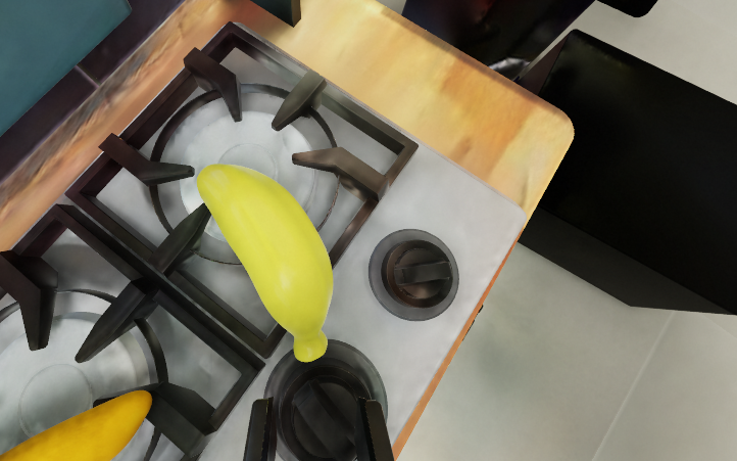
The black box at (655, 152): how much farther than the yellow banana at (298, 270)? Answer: 61.7 cm
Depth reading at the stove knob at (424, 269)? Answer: 15.0 cm
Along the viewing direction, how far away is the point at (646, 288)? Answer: 75.8 cm
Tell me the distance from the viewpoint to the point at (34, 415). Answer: 11.4 cm
